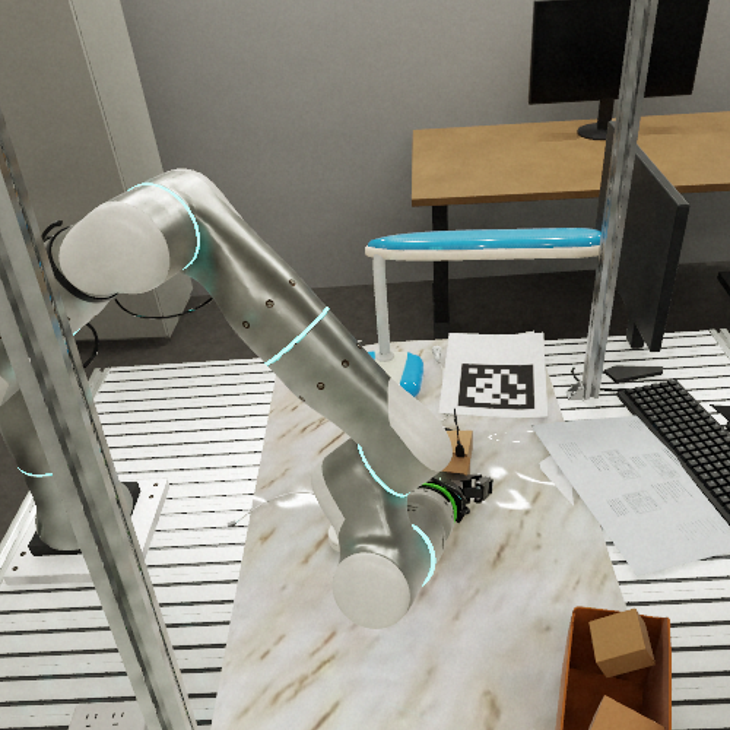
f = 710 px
1. Distance of the white printed paper sheet at (650, 494) from the lens?
a: 86 centimeters b: 123 centimeters
b: 123 centimeters
2. Compute the depth of the spot at (142, 416) in camera coordinates.
a: 36 centimeters b: 17 centimeters c: 75 centimeters d: 156 centimeters
d: 156 centimeters
3. Any idea how far the white printed paper sheet at (650, 494) is from the black keyboard at (700, 446)?
a: 9 centimeters b: 5 centimeters c: 16 centimeters d: 3 centimeters
c: 16 centimeters
4. Quick one: depth of the black keyboard at (700, 446)?
a: 131 centimeters b: 266 centimeters c: 64 centimeters
a: 131 centimeters
5. From the camera, how far is the spot at (549, 332)?
a: 302 centimeters b: 205 centimeters
a: 302 centimeters
